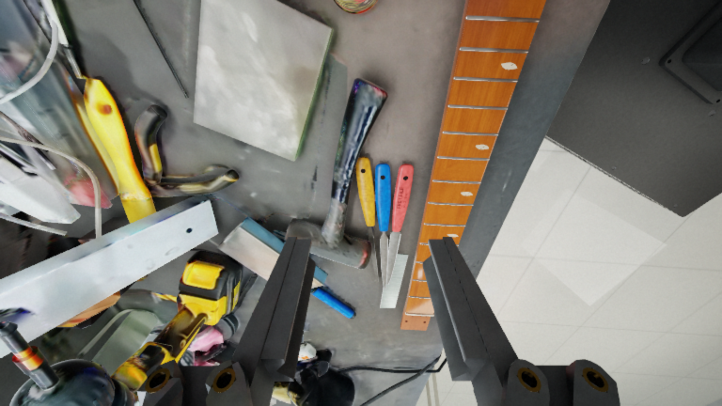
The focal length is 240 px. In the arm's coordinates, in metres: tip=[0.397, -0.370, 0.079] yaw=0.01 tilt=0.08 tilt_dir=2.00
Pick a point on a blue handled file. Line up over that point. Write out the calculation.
Blue handled file: at (383, 189)
Going straight down, the gripper lands at: (369, 155)
Gap right in the picture ~ 0.016 m
Gap up in the picture ~ -0.036 m
Picture right, in the arm's axes = (cos(yaw), sin(yaw)) = (cos(0.01), sin(0.01)) = (1.000, 0.010)
Picture up, in the arm's axes = (-sin(yaw), cos(yaw)) = (-0.010, 1.000)
Move = gap right * picture right + gap up * picture up = 0.016 * (1.000, 0.010) + (-0.036) * (-0.010, 1.000) = (0.016, -0.036) m
New position = tip + move = (0.397, -0.370) + (0.016, -0.036) = (0.413, -0.406) m
Distance to move = sqrt(0.016**2 + (-0.036)**2) = 0.039 m
Already lined up (within 0.02 m)? 0.039 >= 0.02, so no
